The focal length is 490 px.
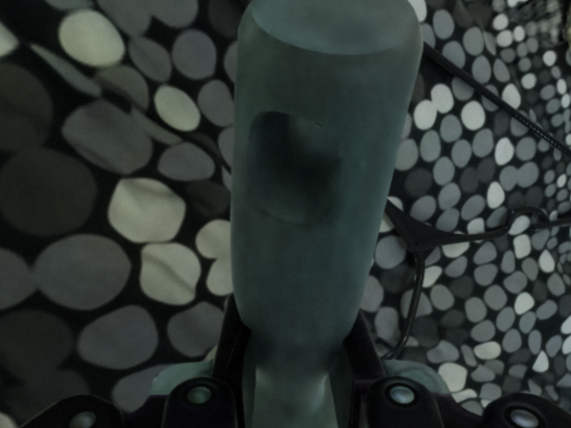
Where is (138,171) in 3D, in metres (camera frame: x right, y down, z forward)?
(-0.081, -0.023, 0.270)

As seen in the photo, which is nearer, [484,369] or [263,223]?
[263,223]

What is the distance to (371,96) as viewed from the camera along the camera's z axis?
0.180ft

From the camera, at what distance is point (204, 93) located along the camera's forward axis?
294mm

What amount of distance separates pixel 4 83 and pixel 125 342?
145mm

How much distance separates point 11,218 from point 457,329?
34.3 cm

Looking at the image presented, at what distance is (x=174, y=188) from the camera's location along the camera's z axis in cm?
28.3

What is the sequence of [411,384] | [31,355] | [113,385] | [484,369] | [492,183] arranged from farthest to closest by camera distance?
[484,369] > [492,183] > [113,385] > [31,355] > [411,384]

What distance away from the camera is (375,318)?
1.231 feet

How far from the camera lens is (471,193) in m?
0.39

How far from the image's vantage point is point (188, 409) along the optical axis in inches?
3.12

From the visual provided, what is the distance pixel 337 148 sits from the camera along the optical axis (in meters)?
0.08

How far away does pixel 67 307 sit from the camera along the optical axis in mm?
248

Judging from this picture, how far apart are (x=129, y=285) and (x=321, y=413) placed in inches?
6.04

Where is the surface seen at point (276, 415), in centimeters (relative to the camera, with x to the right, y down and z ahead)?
(-0.3, 5.8, 13.8)

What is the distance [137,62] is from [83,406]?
0.723 ft

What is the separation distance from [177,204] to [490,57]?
273 millimetres

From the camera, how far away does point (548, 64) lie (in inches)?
16.58

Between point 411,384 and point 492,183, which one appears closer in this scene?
point 411,384

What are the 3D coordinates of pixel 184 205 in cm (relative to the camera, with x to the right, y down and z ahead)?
(-5.8, -0.5, 28.1)

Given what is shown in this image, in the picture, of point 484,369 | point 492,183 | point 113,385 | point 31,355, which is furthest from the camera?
point 484,369

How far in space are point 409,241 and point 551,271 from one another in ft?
0.60

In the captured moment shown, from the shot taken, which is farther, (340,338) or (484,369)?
(484,369)
